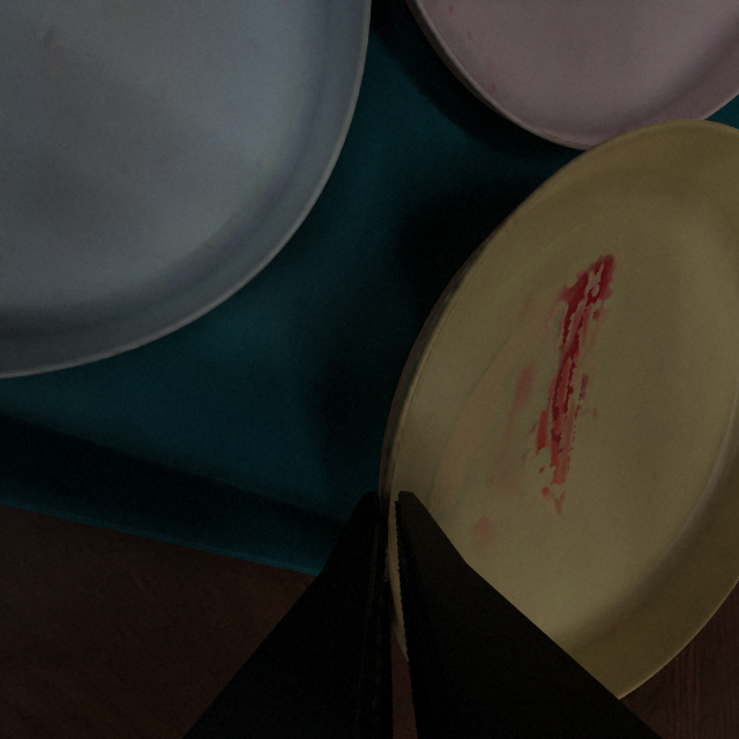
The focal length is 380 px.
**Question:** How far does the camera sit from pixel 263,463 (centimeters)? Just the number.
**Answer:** 14.0

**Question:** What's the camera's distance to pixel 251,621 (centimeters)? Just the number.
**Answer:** 15.8

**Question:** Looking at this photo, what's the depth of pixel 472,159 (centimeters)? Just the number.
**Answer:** 14.0

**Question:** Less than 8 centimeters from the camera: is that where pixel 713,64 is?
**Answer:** No

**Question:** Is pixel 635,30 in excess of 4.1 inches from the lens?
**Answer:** Yes

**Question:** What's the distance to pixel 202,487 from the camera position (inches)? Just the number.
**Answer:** 5.1

